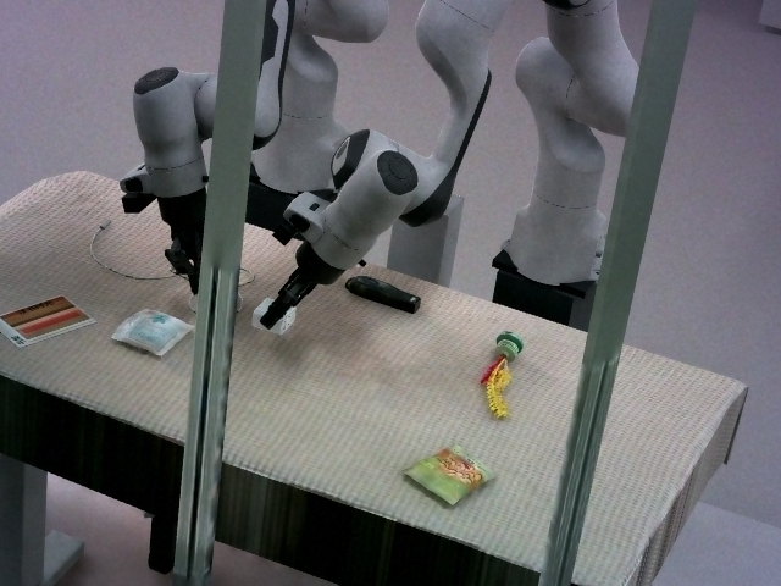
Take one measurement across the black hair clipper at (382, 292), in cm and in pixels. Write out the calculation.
Actual size ~ 13.0 cm
Edges: (346, 281), (419, 305)
Apparent size = sqrt((419 - 346)**2 + (305 - 281)**2) = 77 px
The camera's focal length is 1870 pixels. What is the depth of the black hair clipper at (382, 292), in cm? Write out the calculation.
Depth = focal length * actual size / apparent size = 1870 * 13.0 / 77 = 315.7 cm
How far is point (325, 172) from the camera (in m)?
3.284
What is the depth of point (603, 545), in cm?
254.2
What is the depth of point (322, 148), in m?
3.263
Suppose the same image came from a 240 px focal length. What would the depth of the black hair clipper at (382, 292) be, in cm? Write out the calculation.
Depth = focal length * actual size / apparent size = 240 * 13.0 / 77 = 40.5 cm
